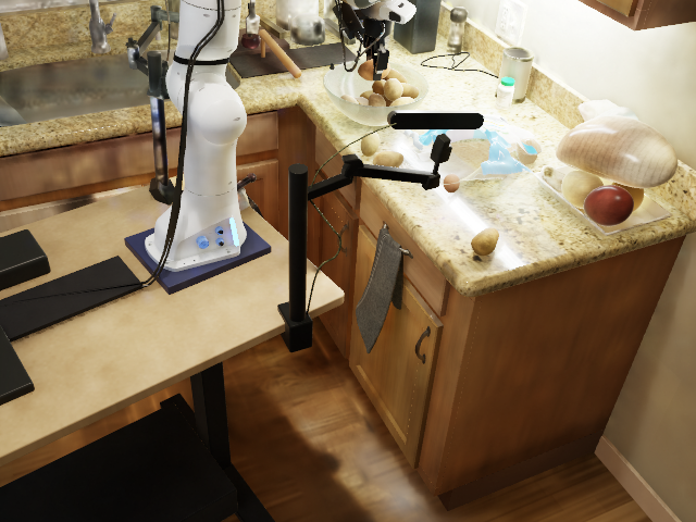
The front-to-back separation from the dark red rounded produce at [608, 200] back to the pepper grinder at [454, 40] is 0.77 metres.
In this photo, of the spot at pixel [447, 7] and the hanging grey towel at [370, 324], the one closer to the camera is the hanging grey towel at [370, 324].
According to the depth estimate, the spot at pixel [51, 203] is 2.07 metres from the camera.
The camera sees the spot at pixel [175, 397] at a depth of 2.31 metres.
